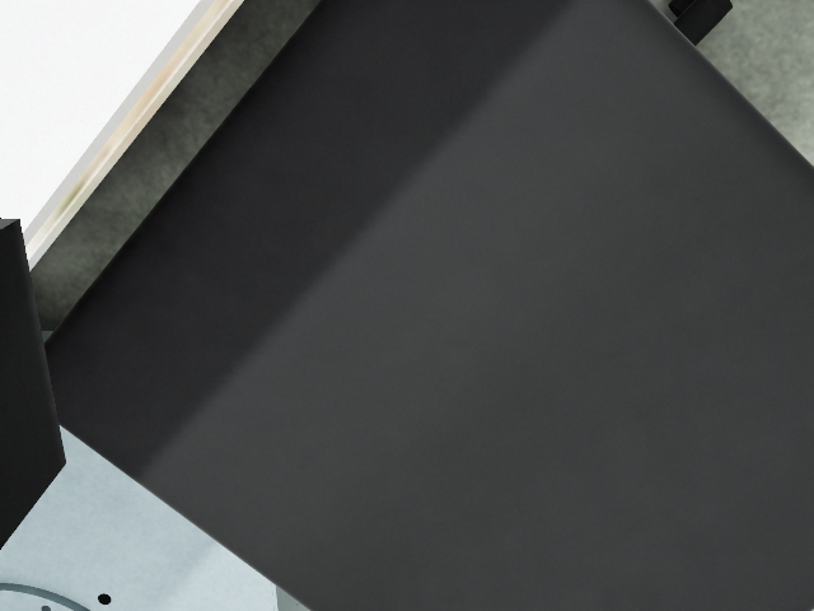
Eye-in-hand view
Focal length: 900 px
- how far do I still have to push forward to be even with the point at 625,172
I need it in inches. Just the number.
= 14
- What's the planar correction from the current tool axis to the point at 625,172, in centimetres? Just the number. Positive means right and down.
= [9, 6]
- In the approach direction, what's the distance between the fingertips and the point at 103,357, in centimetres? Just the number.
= 37
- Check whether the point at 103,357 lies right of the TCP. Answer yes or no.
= no
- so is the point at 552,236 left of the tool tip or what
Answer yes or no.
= no
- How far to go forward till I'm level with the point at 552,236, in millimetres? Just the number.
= 366
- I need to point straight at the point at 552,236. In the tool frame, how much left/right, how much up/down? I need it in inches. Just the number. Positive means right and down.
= [2, 4]
